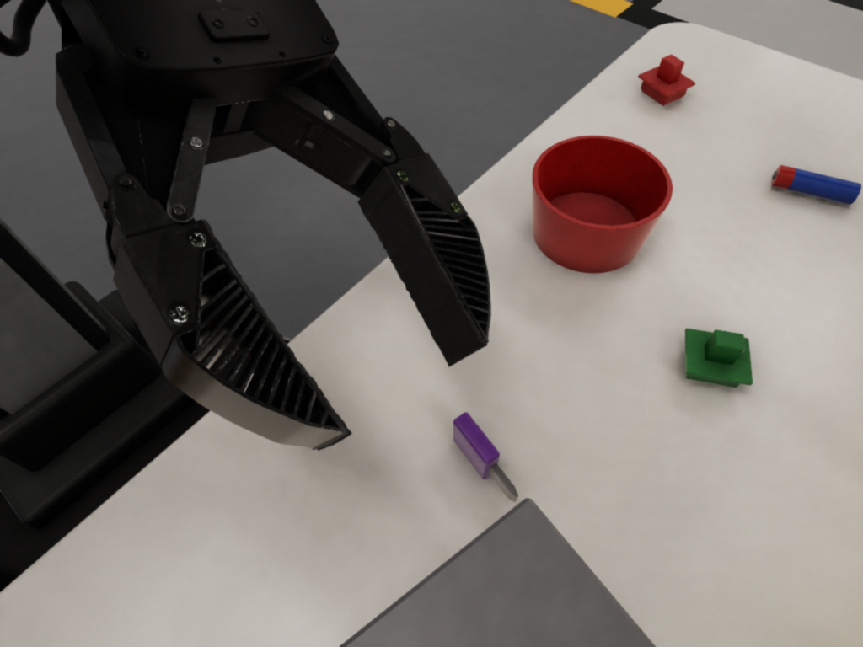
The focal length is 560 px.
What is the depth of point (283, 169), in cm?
142.0
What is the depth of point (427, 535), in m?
0.261
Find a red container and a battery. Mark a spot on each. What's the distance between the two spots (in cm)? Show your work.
Red container: pixel (582, 195), depth ~ 37.8 cm
Battery: pixel (812, 185), depth ~ 36.7 cm
Gap across the image ~ 14.7 cm
Depth gap = 37.8 - 36.7 = 1.1 cm
Distance = sqrt(gap across the image**2 + depth gap**2) = sqrt(14.7**2 + 1.1**2) = 14.7 cm
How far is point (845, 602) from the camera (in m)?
0.241
